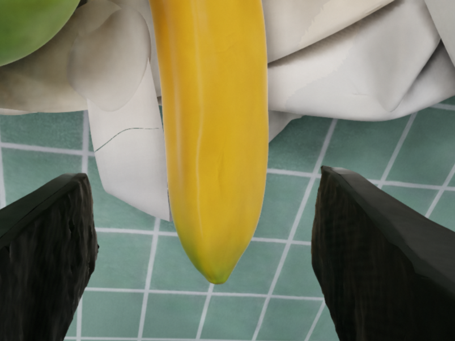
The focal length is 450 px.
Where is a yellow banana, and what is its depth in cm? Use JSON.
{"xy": [192, 42], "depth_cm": 13.1}
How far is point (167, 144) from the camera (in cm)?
15.0
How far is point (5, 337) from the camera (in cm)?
7.3
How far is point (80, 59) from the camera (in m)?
0.151
